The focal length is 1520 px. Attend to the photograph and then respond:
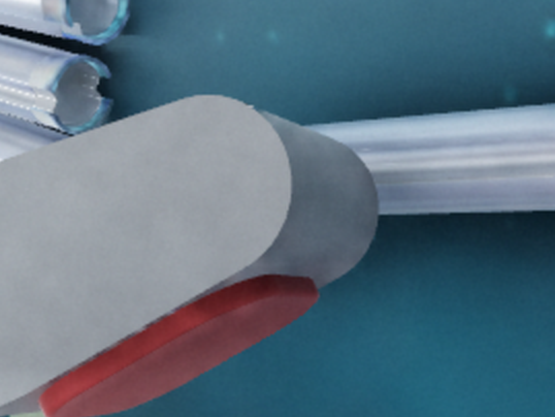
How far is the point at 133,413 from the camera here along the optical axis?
0.263m

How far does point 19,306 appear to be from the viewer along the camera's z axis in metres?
0.164

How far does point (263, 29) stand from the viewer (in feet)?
0.701

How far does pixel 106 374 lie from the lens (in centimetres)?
16.2

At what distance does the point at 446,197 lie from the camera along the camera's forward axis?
181 millimetres

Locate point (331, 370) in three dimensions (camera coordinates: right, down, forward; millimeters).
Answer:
(8, 24, 222)

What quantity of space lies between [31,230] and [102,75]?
0.080m

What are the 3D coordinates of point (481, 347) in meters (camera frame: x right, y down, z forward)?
(0.027, 0.018, 0.200)

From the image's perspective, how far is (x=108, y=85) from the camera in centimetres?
24.3

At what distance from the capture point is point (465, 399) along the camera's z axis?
0.670 feet

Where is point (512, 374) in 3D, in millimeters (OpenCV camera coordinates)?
(31, 22, 197)

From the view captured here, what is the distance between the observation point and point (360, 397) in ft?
0.720

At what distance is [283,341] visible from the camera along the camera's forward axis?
228 mm
